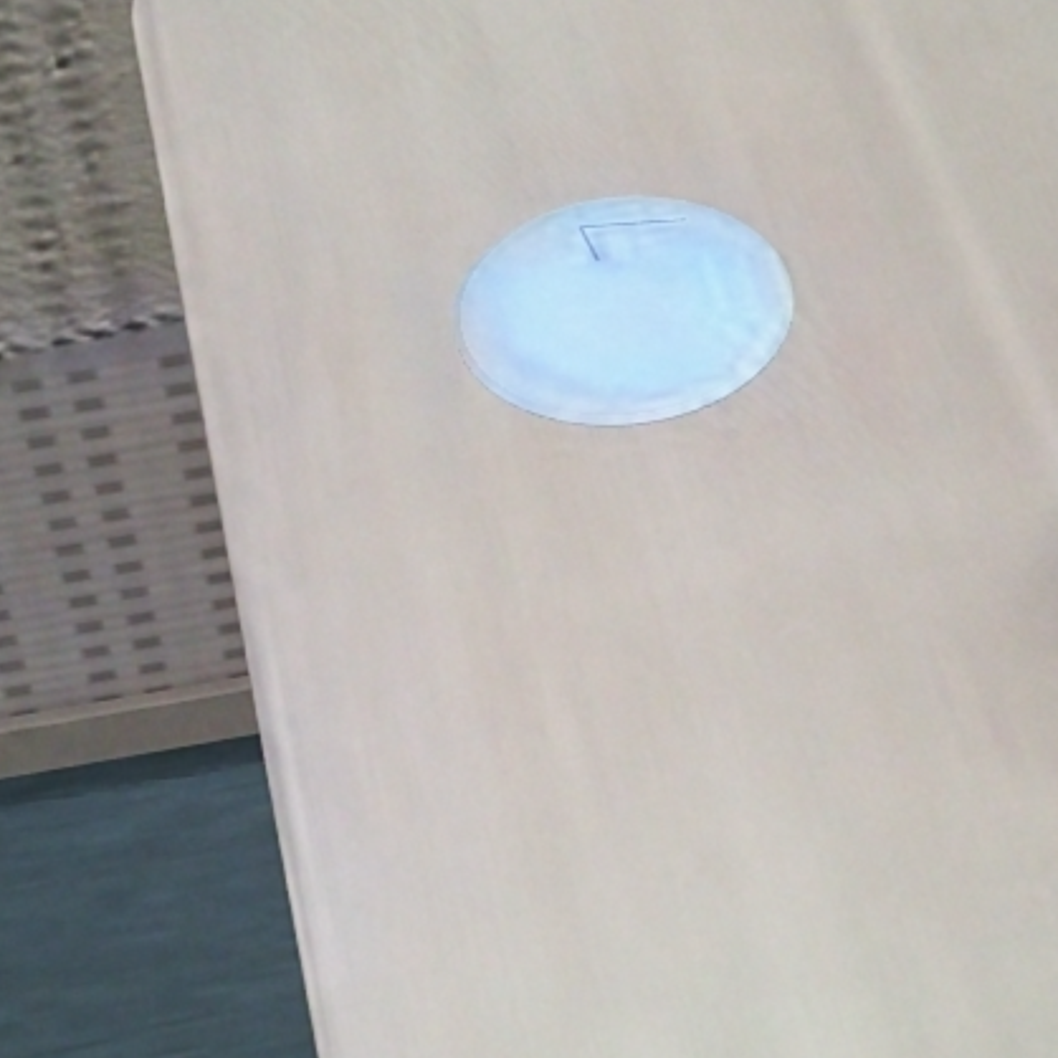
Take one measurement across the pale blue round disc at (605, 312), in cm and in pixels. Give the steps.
Actual size ≈ 7.8 cm
Edge pixels: (453, 312), (791, 312)
Size in the image = 791 − 453 = 338 px
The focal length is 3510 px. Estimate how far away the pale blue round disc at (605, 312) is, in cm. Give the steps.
Depth = focal length × actual size ÷ size in the image = 3510 × 7.8 ÷ 338 = 81.0 cm
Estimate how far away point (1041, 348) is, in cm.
78.8
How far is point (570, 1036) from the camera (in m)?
0.667
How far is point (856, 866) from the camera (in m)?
0.689
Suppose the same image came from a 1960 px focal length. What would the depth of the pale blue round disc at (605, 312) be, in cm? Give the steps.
Depth = focal length × actual size ÷ size in the image = 1960 × 7.8 ÷ 338 = 45.2 cm
